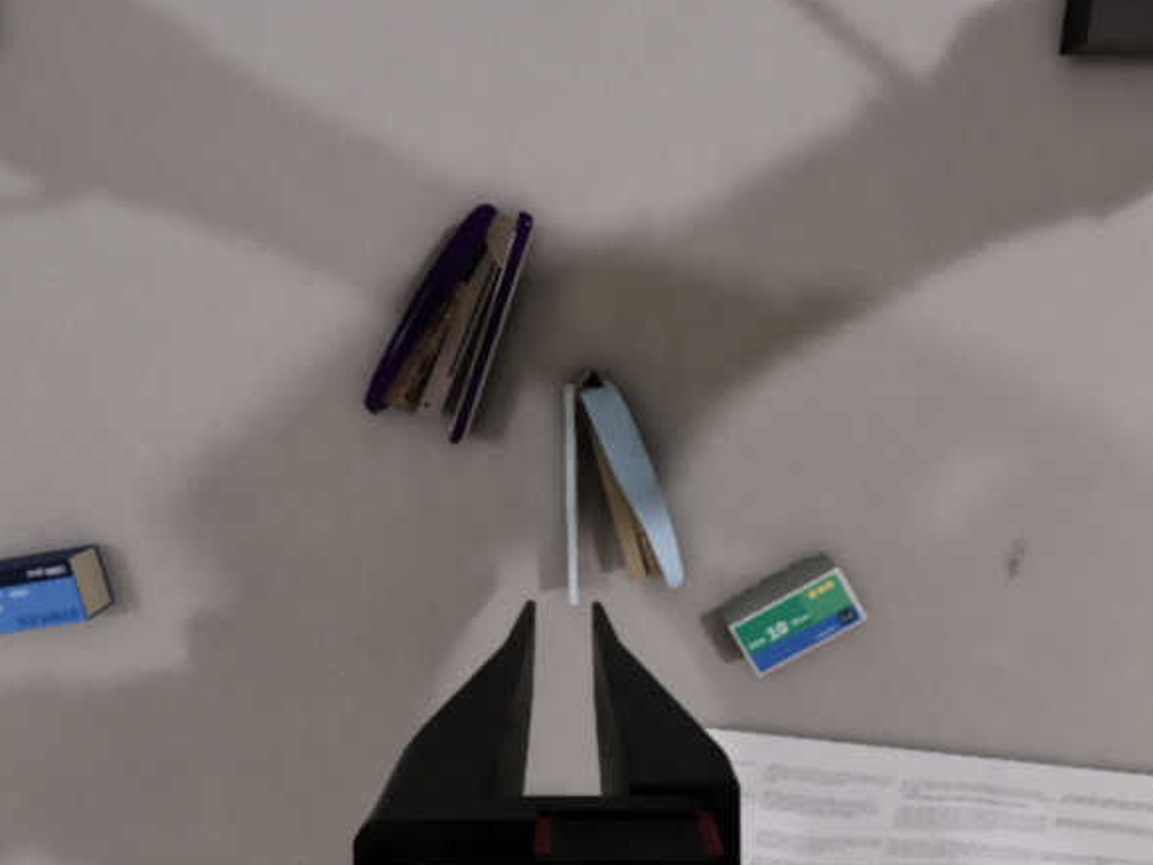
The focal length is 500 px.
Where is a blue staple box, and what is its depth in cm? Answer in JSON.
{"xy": [85, 591], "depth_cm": 21.5}
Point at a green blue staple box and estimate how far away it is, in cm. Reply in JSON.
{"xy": [767, 625], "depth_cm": 21.3}
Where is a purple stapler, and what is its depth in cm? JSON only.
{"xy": [474, 259], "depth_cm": 19.0}
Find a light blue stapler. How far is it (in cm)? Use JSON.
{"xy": [616, 449], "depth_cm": 19.7}
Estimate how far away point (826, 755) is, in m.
0.234
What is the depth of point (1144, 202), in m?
0.203
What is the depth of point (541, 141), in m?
0.200
